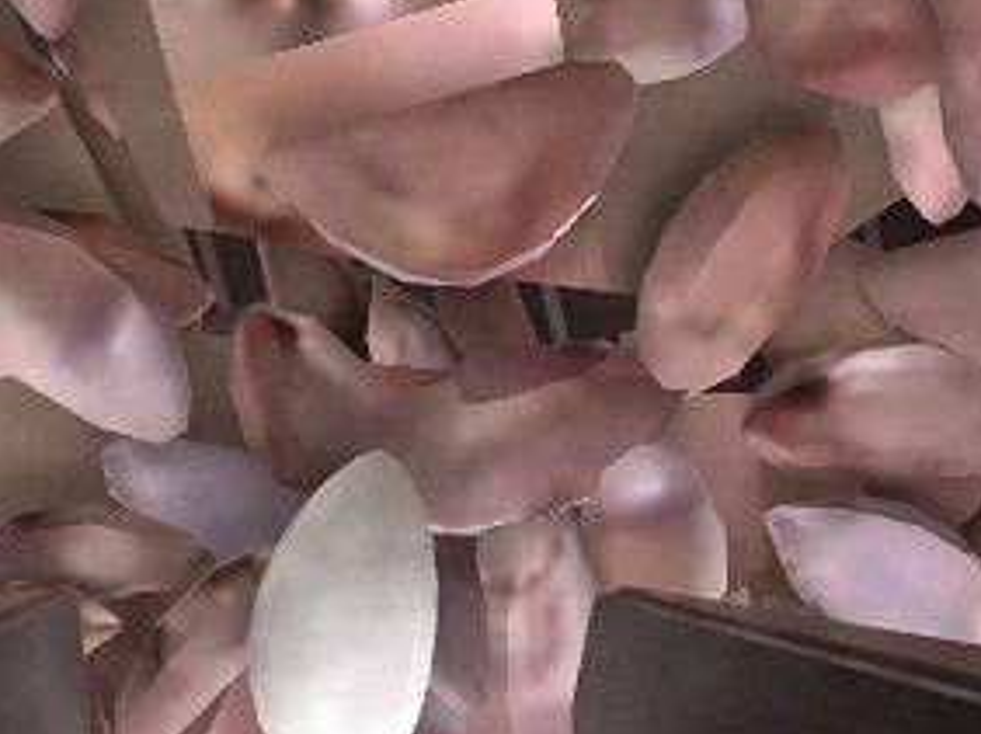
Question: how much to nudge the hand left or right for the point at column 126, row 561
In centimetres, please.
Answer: Left by 1.4 centimetres

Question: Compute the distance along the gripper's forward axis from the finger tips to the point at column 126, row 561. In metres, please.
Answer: 0.014 metres

